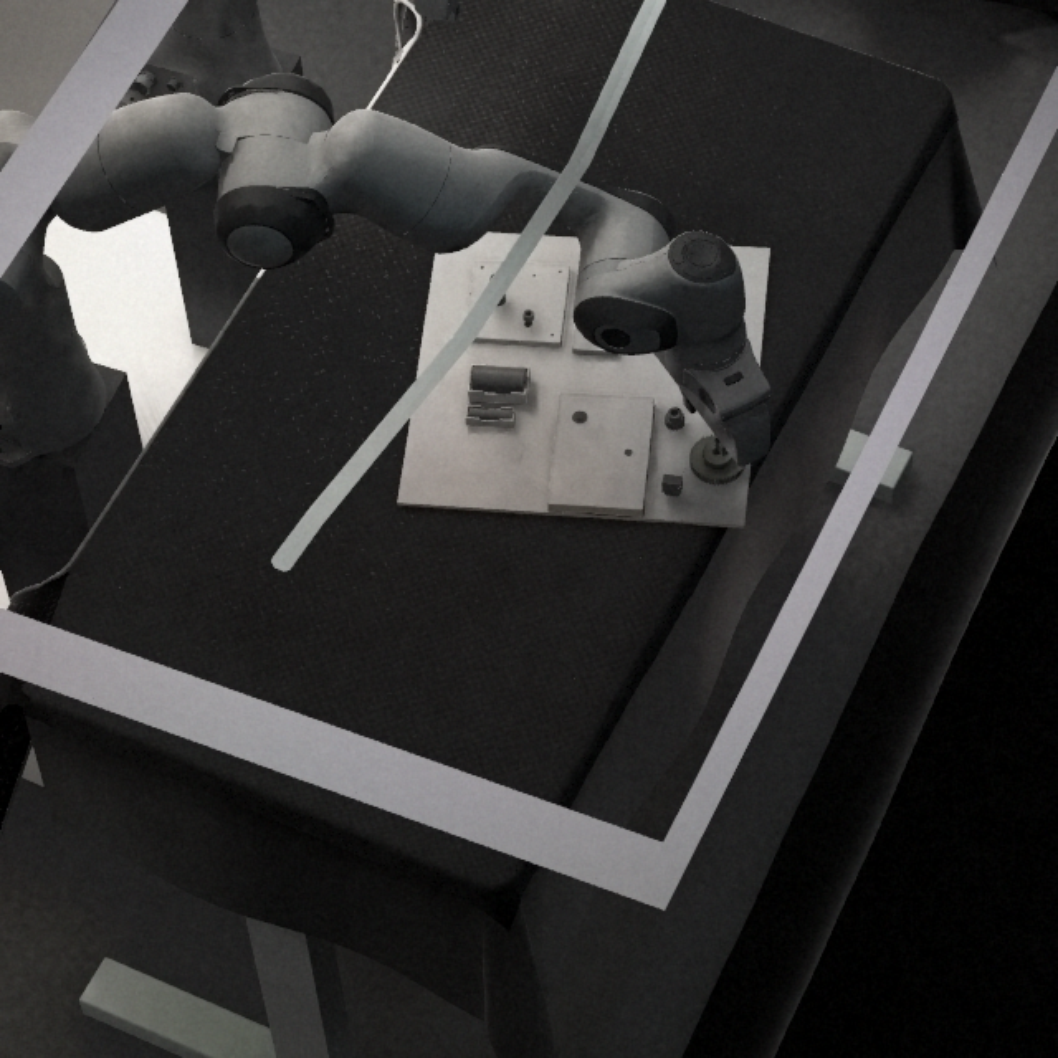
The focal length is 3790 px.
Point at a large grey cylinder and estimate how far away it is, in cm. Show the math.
Position in the image: (483, 374)
Edges: (471, 379), (525, 379)
Apparent size = 525 − 471 = 54 px
Real size ≈ 6.0 cm
Depth = focal length × real size ÷ apparent size = 3790 × 6.0 ÷ 54 = 421.1 cm
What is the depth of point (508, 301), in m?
4.31
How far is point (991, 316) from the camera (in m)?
5.29
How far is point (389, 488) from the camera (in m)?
4.19
